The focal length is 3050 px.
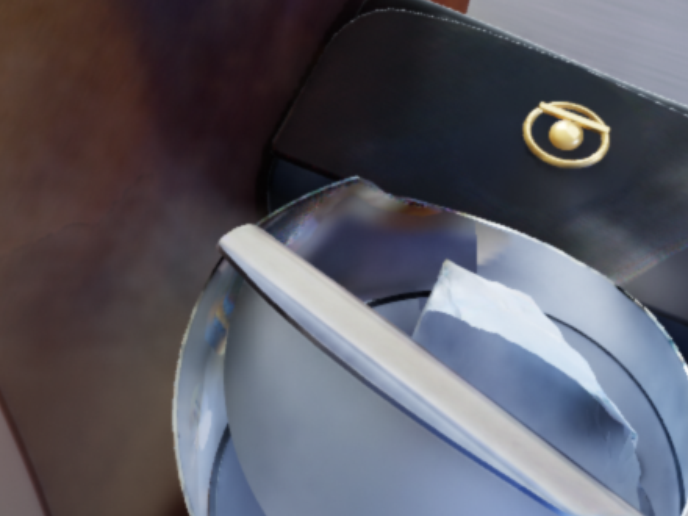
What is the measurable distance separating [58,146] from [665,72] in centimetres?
33.9

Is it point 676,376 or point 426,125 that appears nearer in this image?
point 676,376

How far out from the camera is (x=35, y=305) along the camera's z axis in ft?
2.265

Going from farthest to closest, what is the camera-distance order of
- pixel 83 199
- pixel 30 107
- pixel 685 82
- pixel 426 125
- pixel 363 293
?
1. pixel 685 82
2. pixel 426 125
3. pixel 363 293
4. pixel 83 199
5. pixel 30 107

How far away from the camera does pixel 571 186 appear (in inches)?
31.01

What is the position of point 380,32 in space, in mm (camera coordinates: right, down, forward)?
(10, -60, 811)

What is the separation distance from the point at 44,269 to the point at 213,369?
1.87 inches

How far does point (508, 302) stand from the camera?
702 mm

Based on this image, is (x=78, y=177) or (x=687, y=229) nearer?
(x=78, y=177)

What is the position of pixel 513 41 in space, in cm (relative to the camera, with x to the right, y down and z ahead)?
(4.5, -5.8, 81.0)

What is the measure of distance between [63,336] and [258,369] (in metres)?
0.050

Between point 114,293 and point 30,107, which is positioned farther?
point 114,293

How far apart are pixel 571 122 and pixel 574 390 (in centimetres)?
13.8

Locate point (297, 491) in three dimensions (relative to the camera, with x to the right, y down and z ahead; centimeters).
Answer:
(-1.0, 5.3, 69.1)

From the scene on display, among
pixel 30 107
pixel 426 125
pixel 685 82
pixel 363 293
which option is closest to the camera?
pixel 30 107

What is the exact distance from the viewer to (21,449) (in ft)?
2.338

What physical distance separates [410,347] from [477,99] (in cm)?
15.6

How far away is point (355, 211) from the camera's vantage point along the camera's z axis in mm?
705

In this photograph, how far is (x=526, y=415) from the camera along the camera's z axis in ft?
2.270

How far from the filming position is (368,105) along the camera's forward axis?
80.0 centimetres

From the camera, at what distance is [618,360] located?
2.403ft

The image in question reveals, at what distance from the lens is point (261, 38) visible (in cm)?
76.8

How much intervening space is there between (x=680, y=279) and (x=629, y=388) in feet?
0.166
